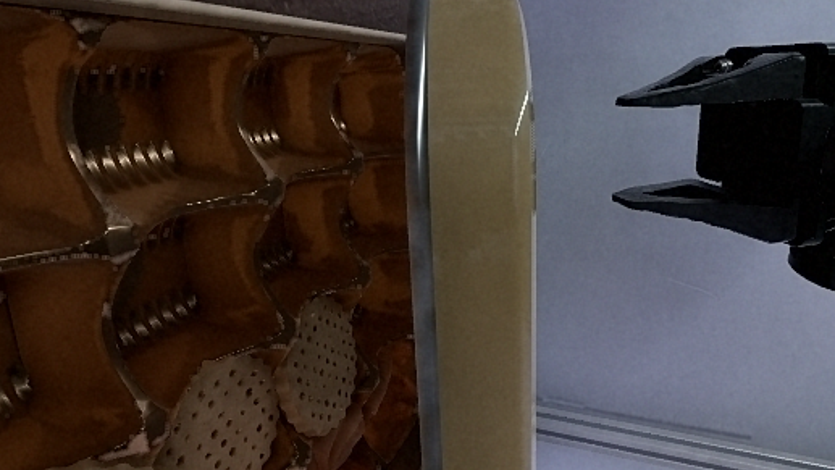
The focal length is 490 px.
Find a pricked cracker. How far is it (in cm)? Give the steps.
Location: (328, 352)
Edges: (295, 427), (344, 312)
Apparent size = √((344 - 295)² + (427 - 312)²) = 125 px
Actual size ≈ 4.5 cm
Distance = focal length × actual size / apparent size = 490 × 4.5 / 125 = 17.6 cm
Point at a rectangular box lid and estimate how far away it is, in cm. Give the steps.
Location: (469, 170)
Edges: (413, 307), (536, 307)
Apparent size = 536 - 413 = 123 px
Actual size ≈ 1.2 cm
Distance = focal length × actual size / apparent size = 490 × 1.2 / 123 = 4.8 cm
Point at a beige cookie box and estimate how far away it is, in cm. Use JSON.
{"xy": [146, 4], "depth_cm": 8.6}
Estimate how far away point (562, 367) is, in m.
0.638
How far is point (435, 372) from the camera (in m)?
0.048
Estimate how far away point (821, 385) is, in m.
0.542
